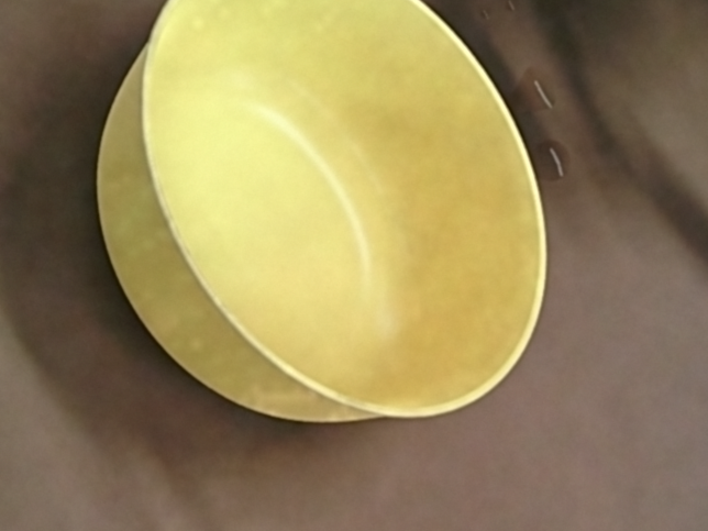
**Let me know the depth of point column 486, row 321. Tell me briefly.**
543 millimeters from the camera.

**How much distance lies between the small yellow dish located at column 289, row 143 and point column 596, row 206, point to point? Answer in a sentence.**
They're about 116 millimeters apart.

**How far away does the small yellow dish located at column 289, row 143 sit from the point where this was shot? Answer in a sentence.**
Its depth is about 568 millimeters.

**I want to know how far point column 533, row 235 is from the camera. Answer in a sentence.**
Point column 533, row 235 sits about 549 millimeters away.

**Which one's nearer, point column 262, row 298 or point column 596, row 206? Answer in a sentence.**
Point column 262, row 298 sits closer.

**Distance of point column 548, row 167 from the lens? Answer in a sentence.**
It's roughly 635 millimeters from the lens.

